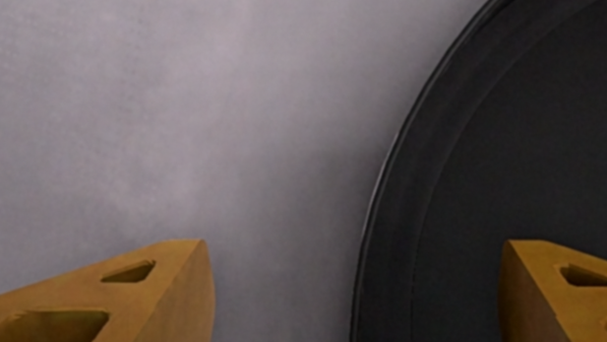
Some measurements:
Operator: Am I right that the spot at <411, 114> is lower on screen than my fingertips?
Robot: no
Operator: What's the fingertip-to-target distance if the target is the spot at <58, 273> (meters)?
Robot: 0.07 m
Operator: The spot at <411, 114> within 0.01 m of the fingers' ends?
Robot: no
